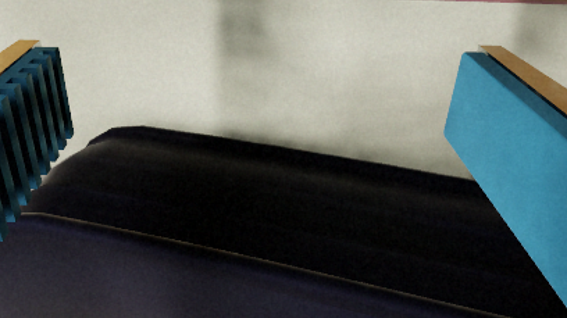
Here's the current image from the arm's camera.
Prompt: Find the depth of the spot at x=192, y=63.
a. 68 millimeters
b. 126 millimeters
c. 235 millimeters
Response: b.

Prompt: I'd like the distance from the camera to the spot at x=273, y=252.
a. 93 millimeters
b. 63 millimeters
Response: a.

Prompt: Is the spot at x=60, y=310 or the spot at x=359, y=117 the nearer one?
a. the spot at x=60, y=310
b. the spot at x=359, y=117
Response: a.

